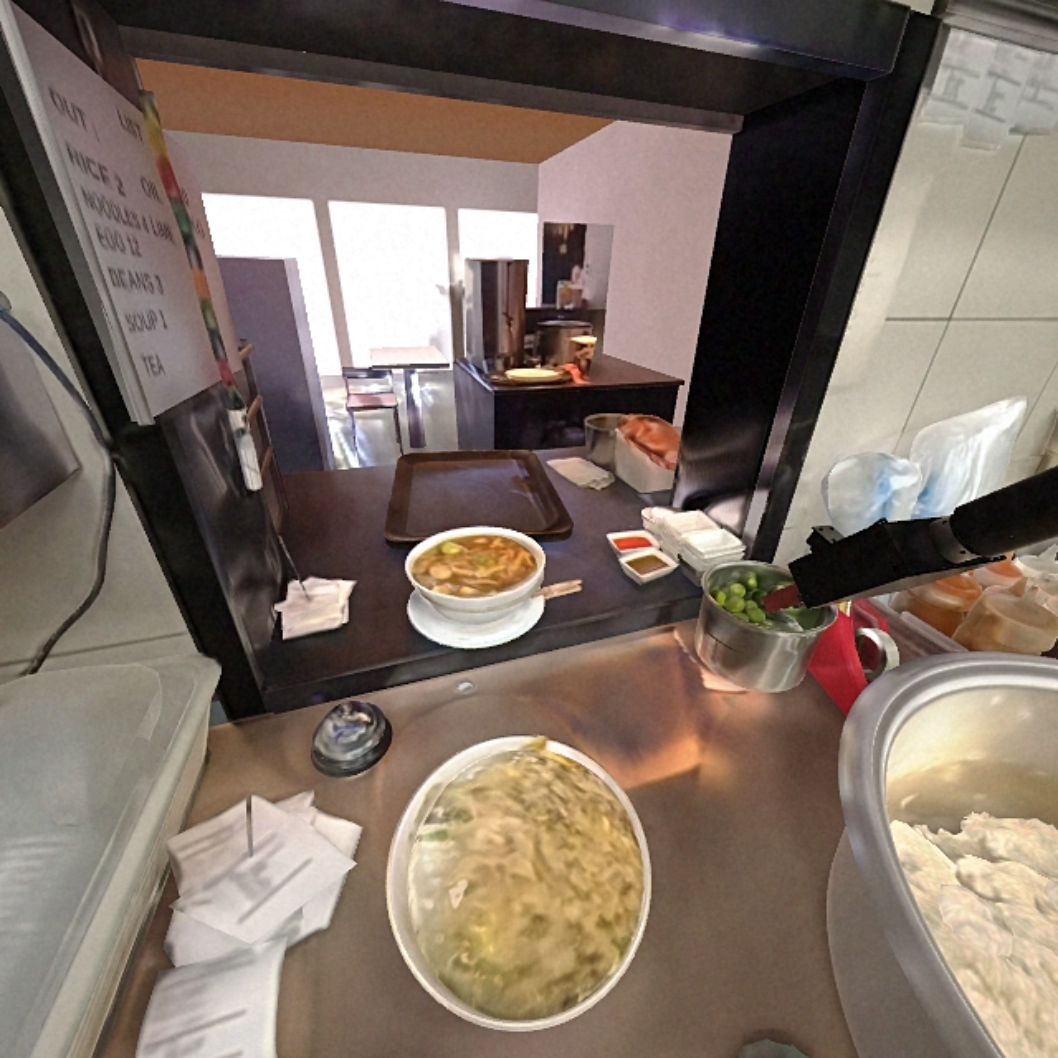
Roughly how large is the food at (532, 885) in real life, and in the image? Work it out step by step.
Real span ≈ 18.4 cm
Edges: (406, 885), (644, 885)
Span in pixels = 644 − 406 = 238 px
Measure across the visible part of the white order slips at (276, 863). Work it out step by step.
Real span ≈ 14.1 cm
Edges: (192, 826), (340, 892)
Span in pixels = √((340 − 192)² + (892 − 826)²) = 162 px
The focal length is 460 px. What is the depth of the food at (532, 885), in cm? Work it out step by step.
Distance from the camera = focal length × real span ÷ span in pixels = 460 × 18.4 ÷ 238 = 35.6 cm
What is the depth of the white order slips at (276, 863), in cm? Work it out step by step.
Distance from the camera = focal length × real span ÷ span in pixels = 460 × 14.1 ÷ 162 = 40.0 cm
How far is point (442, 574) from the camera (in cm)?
61.6
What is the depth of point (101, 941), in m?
0.276
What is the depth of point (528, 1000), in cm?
30.1
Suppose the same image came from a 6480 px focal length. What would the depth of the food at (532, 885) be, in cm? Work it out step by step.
Distance from the camera = focal length × real span ÷ span in pixels = 6480 × 18.4 ÷ 238 = 501.0 cm
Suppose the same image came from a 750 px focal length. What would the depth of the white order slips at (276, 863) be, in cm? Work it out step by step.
Distance from the camera = focal length × real span ÷ span in pixels = 750 × 14.1 ÷ 162 = 65.3 cm
